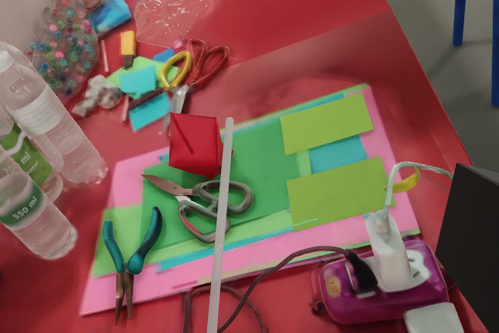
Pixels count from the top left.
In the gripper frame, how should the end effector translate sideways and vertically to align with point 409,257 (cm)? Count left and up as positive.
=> [-18, -24]
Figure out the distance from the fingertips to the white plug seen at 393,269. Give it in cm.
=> 40
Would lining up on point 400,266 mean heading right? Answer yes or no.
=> Yes
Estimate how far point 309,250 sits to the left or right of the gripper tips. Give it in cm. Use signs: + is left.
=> -9
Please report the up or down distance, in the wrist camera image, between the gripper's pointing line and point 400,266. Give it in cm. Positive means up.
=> -22
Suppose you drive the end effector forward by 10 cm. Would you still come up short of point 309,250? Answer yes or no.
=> Yes
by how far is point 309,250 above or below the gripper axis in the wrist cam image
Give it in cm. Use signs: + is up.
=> -22
